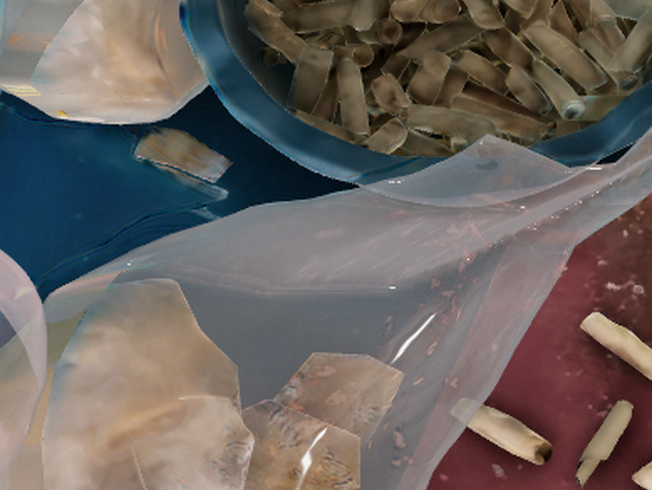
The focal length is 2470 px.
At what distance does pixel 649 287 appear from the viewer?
109.0 centimetres

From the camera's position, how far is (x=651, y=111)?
1026mm

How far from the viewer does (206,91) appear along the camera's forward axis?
116.3cm

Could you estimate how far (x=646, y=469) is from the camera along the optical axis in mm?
1039

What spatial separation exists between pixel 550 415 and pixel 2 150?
290mm

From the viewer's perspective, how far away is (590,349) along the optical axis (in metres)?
1.079

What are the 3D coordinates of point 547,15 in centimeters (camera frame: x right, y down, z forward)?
(9.7, -10.0, 108.4)

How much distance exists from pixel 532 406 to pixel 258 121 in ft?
0.561

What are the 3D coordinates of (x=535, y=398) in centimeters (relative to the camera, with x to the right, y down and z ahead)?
(9.0, 6.6, 107.0)

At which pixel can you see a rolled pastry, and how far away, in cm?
(582, 76), 108.1 cm

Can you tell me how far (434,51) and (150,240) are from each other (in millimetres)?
157

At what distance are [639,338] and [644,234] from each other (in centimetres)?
5.1

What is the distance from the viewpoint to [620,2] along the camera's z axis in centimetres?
107.4

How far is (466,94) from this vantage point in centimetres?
111.1

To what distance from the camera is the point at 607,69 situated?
3.511ft
